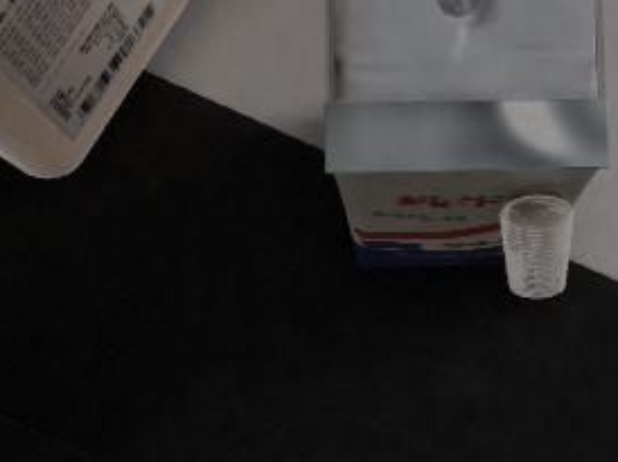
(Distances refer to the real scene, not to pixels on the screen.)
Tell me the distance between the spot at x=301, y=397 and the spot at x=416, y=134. 111 mm
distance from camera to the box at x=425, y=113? 236 mm
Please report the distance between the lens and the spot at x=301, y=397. 332 mm
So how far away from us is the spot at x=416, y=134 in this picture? 235 mm
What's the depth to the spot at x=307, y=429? 331 mm
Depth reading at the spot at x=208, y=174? 341 mm
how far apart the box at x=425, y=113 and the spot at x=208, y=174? 113 mm
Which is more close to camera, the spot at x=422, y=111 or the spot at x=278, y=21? the spot at x=422, y=111
